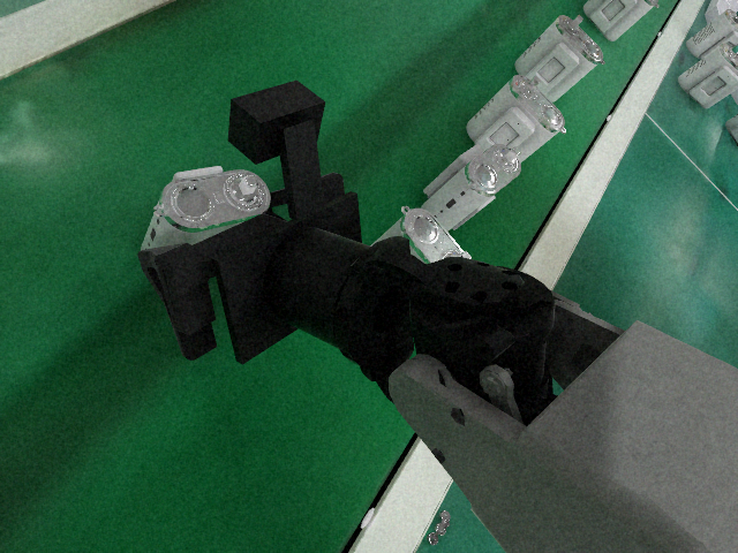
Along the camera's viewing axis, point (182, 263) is 11.8 in out.
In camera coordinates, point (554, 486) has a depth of 7.9 in.
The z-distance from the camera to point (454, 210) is 21.2 in.
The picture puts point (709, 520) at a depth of 7.0 in.
